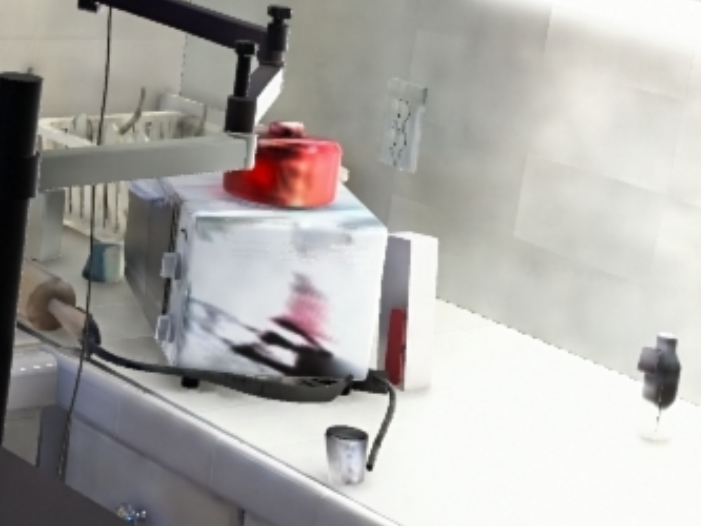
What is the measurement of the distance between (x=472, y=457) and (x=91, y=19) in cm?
108.4

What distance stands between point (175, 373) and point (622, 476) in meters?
0.477

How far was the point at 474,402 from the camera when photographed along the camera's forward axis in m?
2.201

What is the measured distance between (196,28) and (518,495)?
0.551m

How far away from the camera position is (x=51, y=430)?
2.174 m

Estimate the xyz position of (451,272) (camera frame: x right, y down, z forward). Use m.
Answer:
(0.131, 0.013, 2.583)

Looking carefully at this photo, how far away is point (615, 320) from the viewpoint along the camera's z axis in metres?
2.388

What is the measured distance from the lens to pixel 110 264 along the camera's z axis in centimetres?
244.9

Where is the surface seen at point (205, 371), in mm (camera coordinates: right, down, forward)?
(-154, 115, 2091)

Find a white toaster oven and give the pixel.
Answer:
(243, 320)

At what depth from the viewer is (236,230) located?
206.5cm

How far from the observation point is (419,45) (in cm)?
259.5

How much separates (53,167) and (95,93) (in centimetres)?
144.6

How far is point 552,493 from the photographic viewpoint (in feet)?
6.431

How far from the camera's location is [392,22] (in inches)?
103.50
